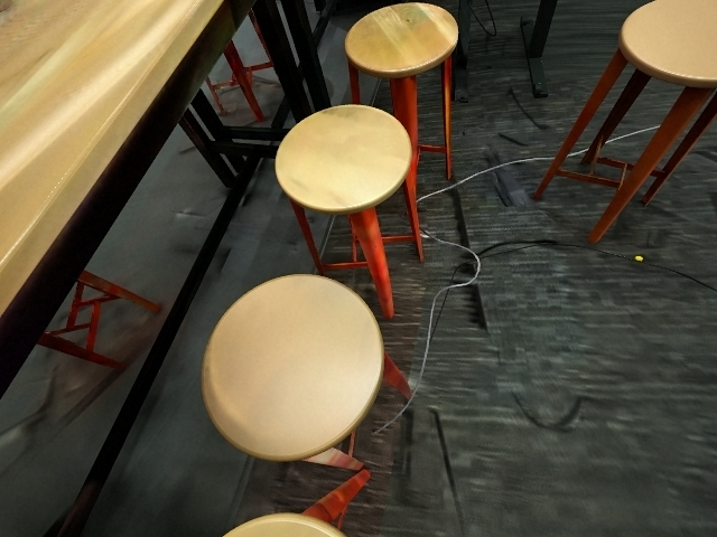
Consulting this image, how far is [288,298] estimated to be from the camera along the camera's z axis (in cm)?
69.7

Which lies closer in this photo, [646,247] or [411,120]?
[411,120]

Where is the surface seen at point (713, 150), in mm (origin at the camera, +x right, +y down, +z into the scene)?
(1449, -483, 1451)

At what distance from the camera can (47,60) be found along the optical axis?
665mm

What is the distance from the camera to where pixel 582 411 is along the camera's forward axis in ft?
3.595

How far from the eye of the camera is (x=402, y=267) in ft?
4.664

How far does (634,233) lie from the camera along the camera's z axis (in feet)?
4.390

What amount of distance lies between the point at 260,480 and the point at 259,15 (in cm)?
136.4

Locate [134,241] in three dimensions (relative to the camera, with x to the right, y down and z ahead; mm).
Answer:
(-1078, -132, 1713)

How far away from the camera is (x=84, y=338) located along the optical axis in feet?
4.921

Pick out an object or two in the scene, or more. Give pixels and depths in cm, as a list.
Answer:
- stool [308, 382]: 61.9 cm

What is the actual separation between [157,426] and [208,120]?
47.59 inches

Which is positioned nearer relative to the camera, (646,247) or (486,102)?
(646,247)

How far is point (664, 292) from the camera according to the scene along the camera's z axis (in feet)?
4.006

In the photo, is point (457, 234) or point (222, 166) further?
point (222, 166)

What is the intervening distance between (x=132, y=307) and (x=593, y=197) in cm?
198.1

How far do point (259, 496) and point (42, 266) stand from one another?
961 millimetres

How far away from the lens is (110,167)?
22.89 inches
